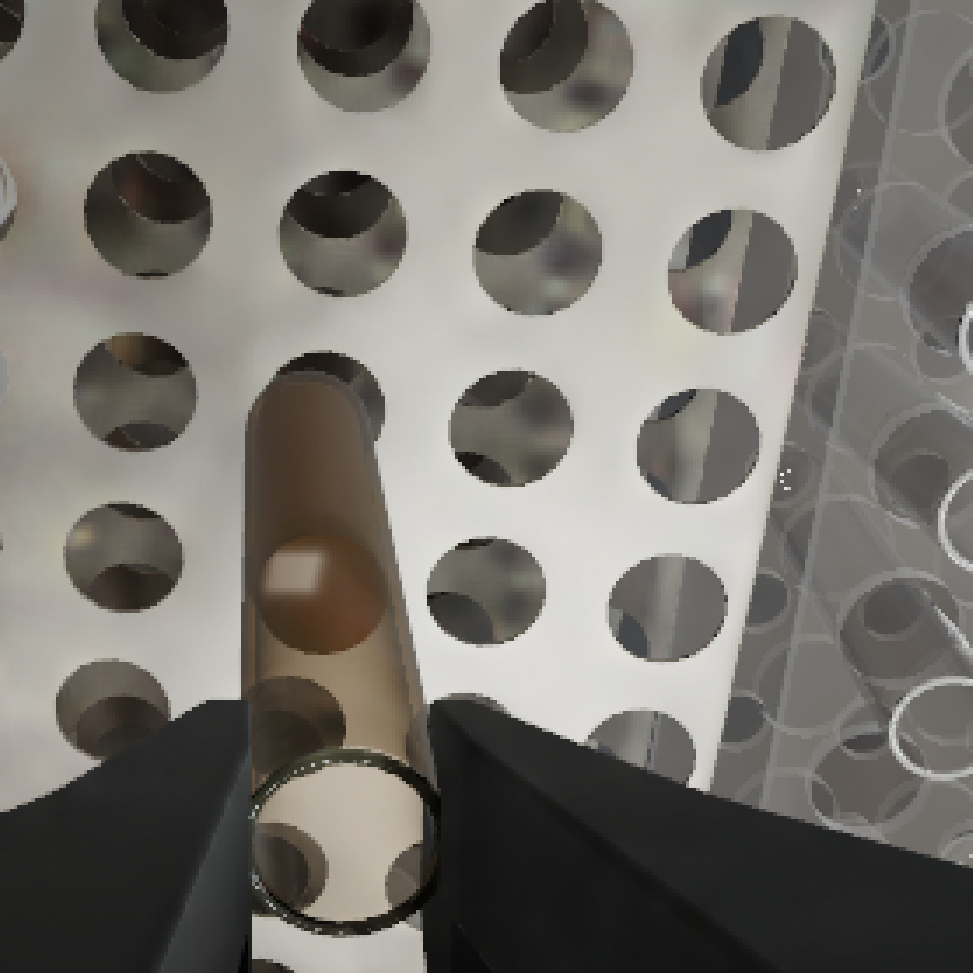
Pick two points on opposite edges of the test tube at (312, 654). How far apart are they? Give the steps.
True size ≈ 1.1 cm
Endpoints: (241, 658), (415, 649)
Apparent size = √((415 - 241)² + (658 - 649)²) = 174 px
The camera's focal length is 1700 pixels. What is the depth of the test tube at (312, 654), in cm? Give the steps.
Depth = focal length · true size / apparent size = 1700 · 1.1 / 174 = 10.7 cm
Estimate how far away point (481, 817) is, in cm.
7.6
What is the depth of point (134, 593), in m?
0.239
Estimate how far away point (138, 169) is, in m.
0.218
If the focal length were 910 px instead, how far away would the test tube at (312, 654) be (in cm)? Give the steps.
Depth = focal length · true size / apparent size = 910 · 1.1 / 174 = 5.8 cm
